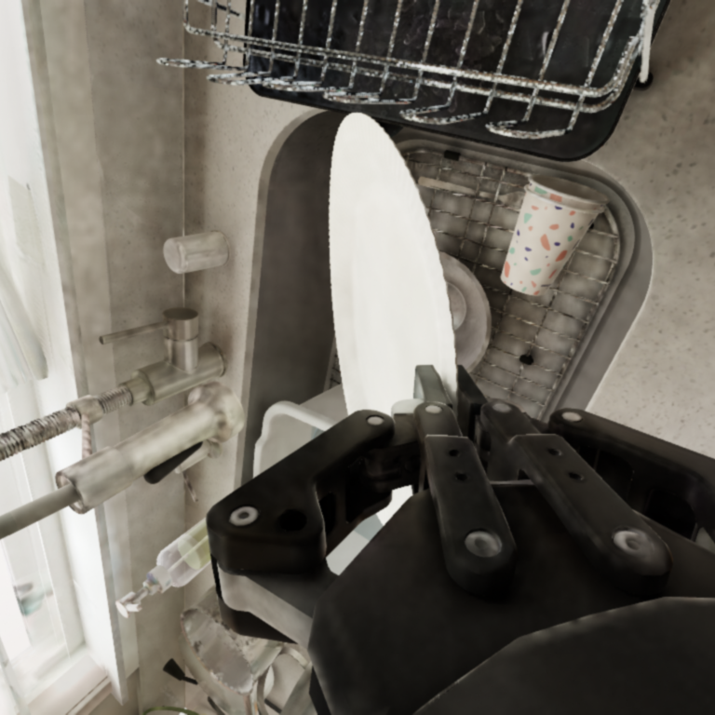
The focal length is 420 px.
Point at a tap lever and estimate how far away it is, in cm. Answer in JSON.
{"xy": [182, 330], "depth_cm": 53.2}
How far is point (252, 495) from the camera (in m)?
0.089
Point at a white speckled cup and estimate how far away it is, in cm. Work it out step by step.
Position in the image: (527, 272)
Edge pixels: (534, 295), (562, 204)
Size in pixels = sqrt((562 - 534)^2 + (295 - 204)^2) = 95 px
Actual size: about 11.1 cm
Depth = focal length * actual size / size in pixels = 420 * 11.1 / 95 = 49.1 cm
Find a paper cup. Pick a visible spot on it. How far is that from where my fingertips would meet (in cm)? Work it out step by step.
Where the fingertips would meet: at (436, 389), depth: about 17.2 cm
Paper cup: at (558, 194), depth: about 44.1 cm
Forward = object depth - fingertip depth = 44.1 - 17.2 = 26.9 cm
Right of the fingertips: about 17.5 cm
Down from the fingertips: about -18.3 cm
Distance = sqrt(forward^2 + right^2 + down^2) = sqrt(26.9^2 + 17.5^2 + (-18.3)^2) = 36.9 cm
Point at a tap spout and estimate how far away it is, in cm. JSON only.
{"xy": [167, 449], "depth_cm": 31.0}
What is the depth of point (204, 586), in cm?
89.9
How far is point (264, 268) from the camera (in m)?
0.554
